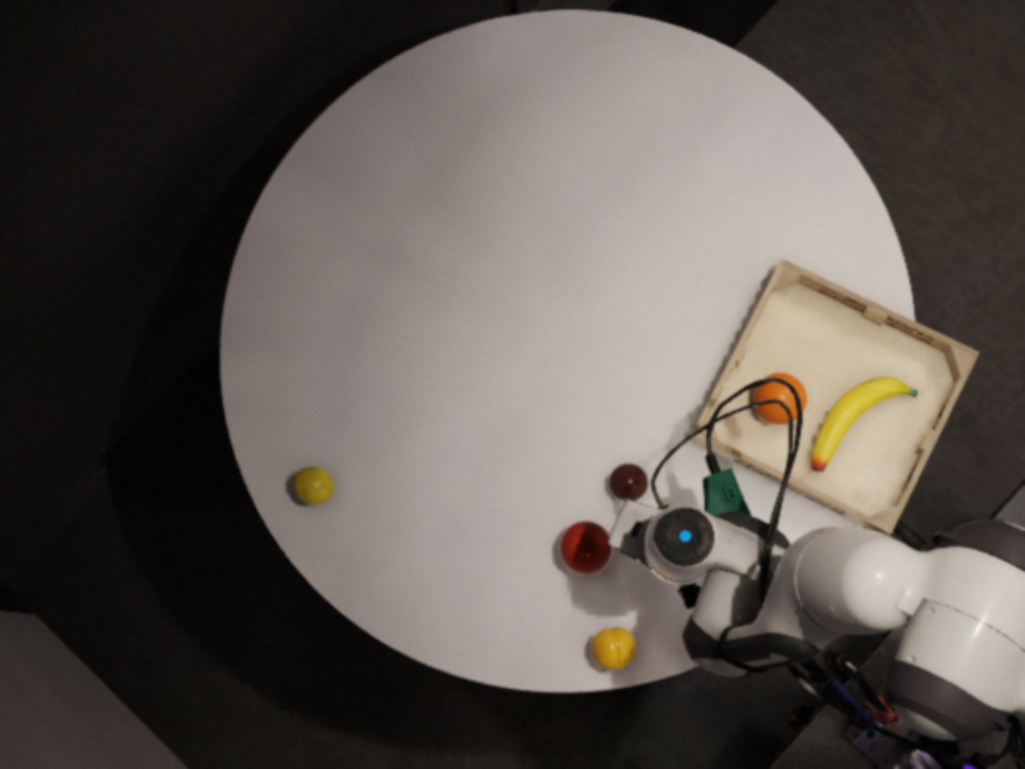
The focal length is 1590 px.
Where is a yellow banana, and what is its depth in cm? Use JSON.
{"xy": [892, 386], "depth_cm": 218.9}
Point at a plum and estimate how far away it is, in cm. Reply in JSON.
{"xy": [631, 487], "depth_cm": 218.1}
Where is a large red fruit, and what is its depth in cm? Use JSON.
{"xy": [586, 559], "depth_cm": 214.8}
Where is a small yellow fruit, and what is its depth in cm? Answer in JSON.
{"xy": [309, 478], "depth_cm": 221.0}
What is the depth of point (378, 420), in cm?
227.2
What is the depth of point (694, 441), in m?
2.223
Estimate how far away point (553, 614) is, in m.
2.202
